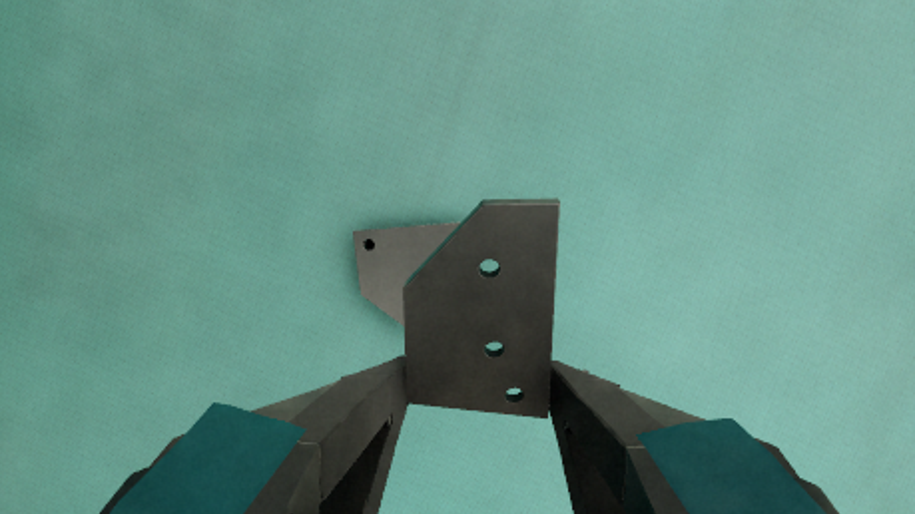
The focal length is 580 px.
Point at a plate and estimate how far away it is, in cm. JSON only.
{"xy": [465, 293], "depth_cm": 14.2}
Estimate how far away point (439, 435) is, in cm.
27.7
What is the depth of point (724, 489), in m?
0.09
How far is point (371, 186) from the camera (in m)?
0.25
